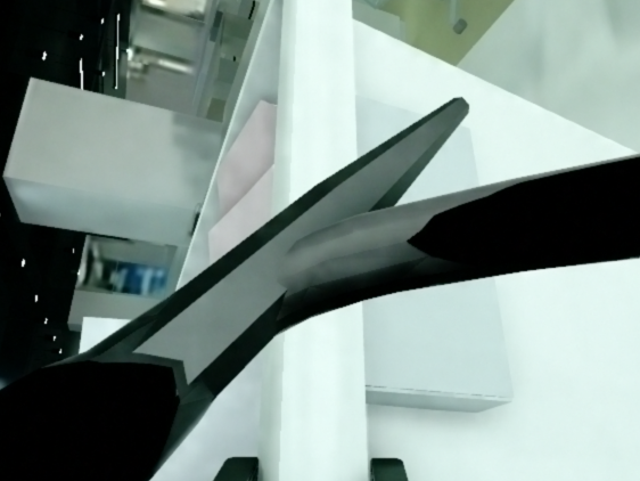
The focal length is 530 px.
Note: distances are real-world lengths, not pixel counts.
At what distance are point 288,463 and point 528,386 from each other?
100mm

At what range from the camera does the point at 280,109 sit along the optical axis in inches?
7.15

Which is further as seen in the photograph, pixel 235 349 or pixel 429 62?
pixel 429 62

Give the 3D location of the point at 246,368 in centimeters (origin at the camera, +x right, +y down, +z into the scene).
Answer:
(-6.7, 11.8, 49.0)

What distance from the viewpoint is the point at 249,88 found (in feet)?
0.939

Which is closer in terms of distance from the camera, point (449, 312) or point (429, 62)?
point (449, 312)

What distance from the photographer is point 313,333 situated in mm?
136

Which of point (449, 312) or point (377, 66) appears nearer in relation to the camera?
point (449, 312)

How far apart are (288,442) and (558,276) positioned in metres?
0.144

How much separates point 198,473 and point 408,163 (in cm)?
47.6

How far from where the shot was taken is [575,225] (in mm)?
18

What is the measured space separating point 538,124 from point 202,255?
297 millimetres

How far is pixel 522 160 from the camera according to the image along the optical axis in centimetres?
24.0

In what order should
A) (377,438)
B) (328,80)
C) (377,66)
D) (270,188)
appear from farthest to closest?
1. (270,188)
2. (377,66)
3. (328,80)
4. (377,438)

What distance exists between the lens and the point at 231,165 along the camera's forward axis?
33.4 centimetres

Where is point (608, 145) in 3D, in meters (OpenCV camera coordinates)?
(0.159, -0.052, 0.284)

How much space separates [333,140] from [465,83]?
4.33 inches

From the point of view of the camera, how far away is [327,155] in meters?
0.165

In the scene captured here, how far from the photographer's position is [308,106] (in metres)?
0.173

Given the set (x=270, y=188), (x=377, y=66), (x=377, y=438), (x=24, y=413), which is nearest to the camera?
(x=24, y=413)

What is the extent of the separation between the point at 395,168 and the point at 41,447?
0.016 m

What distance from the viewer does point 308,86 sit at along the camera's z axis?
0.177 metres

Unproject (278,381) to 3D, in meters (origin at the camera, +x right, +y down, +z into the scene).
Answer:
(-0.010, 0.035, 0.131)
